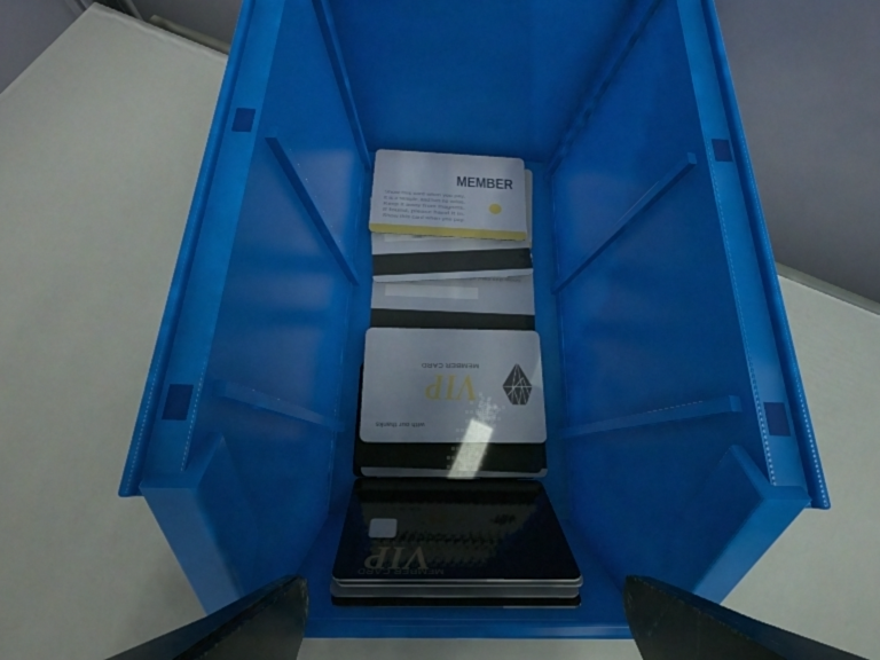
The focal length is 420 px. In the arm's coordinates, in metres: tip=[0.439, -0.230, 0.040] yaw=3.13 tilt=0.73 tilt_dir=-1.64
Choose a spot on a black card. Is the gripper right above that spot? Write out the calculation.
Black card: at (394, 517)
Spot straight below the gripper: (448, 536)
Error right in the image ≈ -0.021 m
Error up in the image ≈ 0.006 m
Image right, in the arm's axes = (cos(yaw), sin(yaw)) = (cos(3.13), sin(3.13)) = (-1.000, 0.012)
Image up, in the arm's axes = (-sin(yaw), cos(yaw)) = (-0.012, -1.000)
Move = error right × image right + error up × image up = -0.021 × (-1.000, 0.012) + 0.006 × (-0.012, -1.000) = (0.021, -0.006) m
New position = tip + move = (0.439, -0.230) + (0.021, -0.006) = (0.460, -0.236) m
Distance to move = √(0.021² + (-0.006)²) = 0.022 m
Lined up (within 0.02 m)? 0.022 ≥ 0.02, so no
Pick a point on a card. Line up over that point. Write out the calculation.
Card: at (466, 382)
Spot straight below the gripper: (448, 536)
Error right in the image ≈ 0.011 m
Error up in the image ≈ 0.063 m
Image right, in the arm's axes = (cos(yaw), sin(yaw)) = (cos(3.13), sin(3.13)) = (-1.000, 0.012)
Image up, in the arm's axes = (-sin(yaw), cos(yaw)) = (-0.012, -1.000)
Move = error right × image right + error up × image up = 0.011 × (-1.000, 0.012) + 0.063 × (-0.012, -1.000) = (-0.012, -0.063) m
New position = tip + move = (0.439, -0.230) + (-0.012, -0.063) = (0.427, -0.293) m
Distance to move = √((-0.012)² + (-0.063)²) = 0.064 m
Lined up already (within 0.02 m)? 0.064 ≥ 0.02, so no
